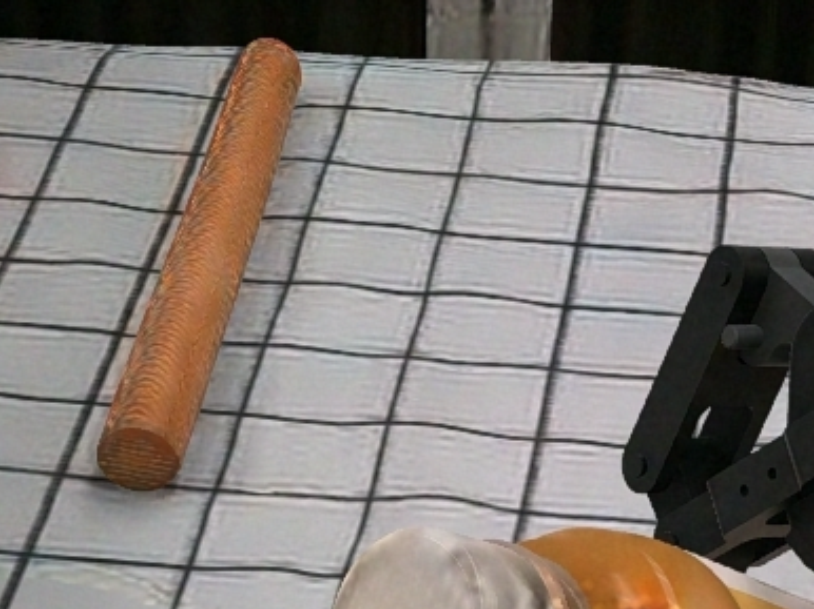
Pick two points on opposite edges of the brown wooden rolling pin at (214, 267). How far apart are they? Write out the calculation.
True size ≈ 2.5 cm
Edges: (167, 252), (242, 277)
Apparent size = sqrt((242 - 167)^2 + (277 - 252)^2) = 79 px
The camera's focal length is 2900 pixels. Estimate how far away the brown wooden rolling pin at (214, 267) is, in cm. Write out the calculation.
Depth = focal length * true size / apparent size = 2900 * 2.5 / 79 = 91.8 cm
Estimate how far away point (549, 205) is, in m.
1.02
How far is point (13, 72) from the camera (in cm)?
106.2
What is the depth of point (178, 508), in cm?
87.0
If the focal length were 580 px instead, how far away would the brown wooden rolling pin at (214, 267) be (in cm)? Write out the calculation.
Depth = focal length * true size / apparent size = 580 * 2.5 / 79 = 18.4 cm
